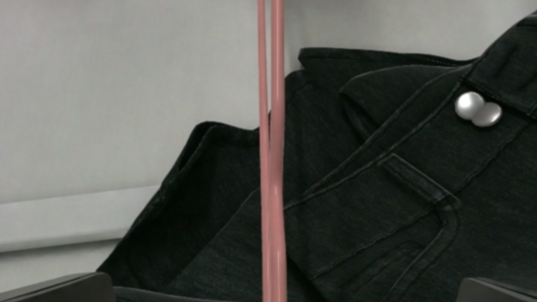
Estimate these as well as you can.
- Measure the sideways offset of the spot at (x=385, y=116) from the jaws. I need it in centimetres. Positive means left.
= -7.1
- Which one is less far from the gripper tips: the spot at (x=416, y=87) or the spot at (x=99, y=41)?
= spot at (x=416, y=87)
- What is the remaining forward travel for the fingers to reach the spot at (x=385, y=116) (centimetres)?
= 23.0
